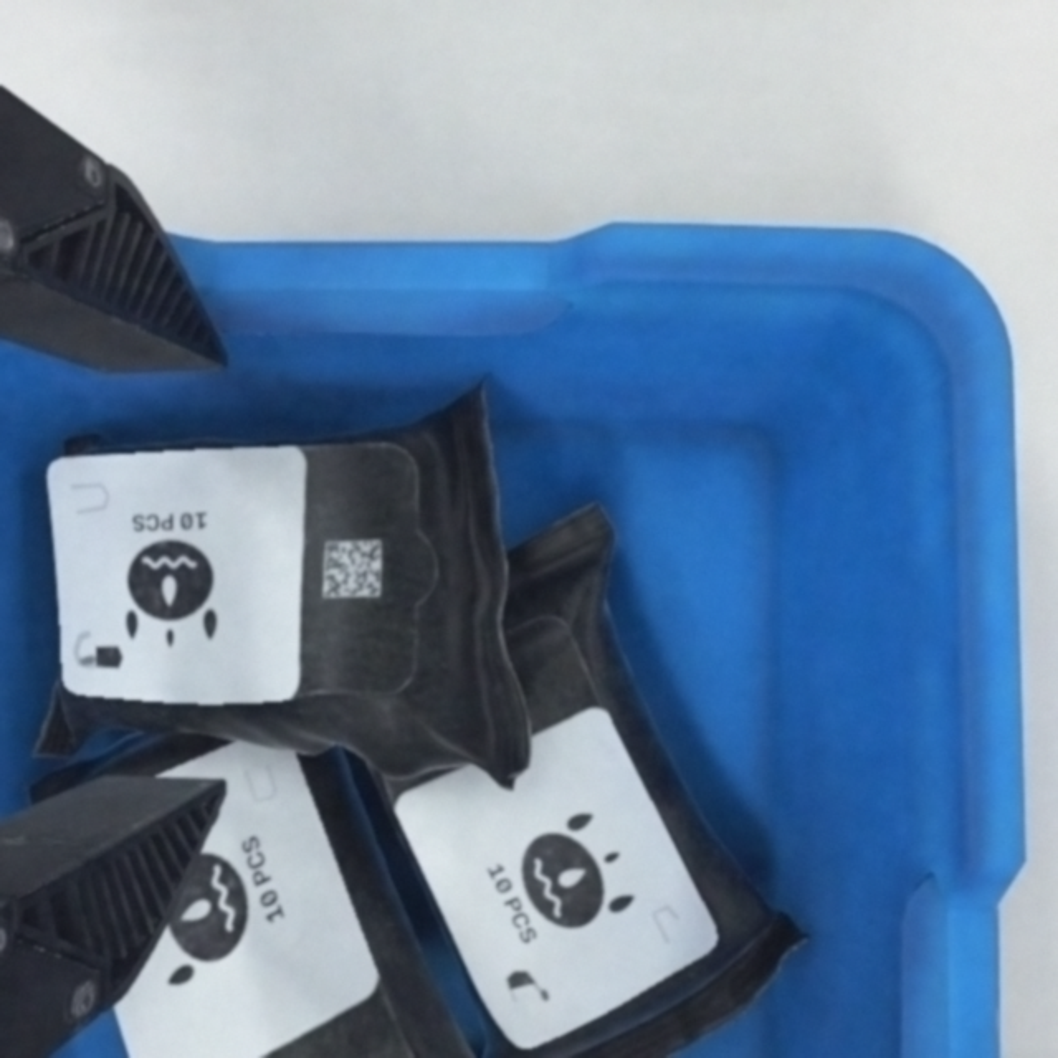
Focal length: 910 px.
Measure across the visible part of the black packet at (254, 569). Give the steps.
True size ≈ 10.5 cm
Edge pixels: (56, 558), (507, 584)
Size in the image = √((507 − 56)² + (584 − 558)²) = 452 px
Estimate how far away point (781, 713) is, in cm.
23.3
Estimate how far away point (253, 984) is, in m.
0.191
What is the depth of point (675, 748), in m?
0.239
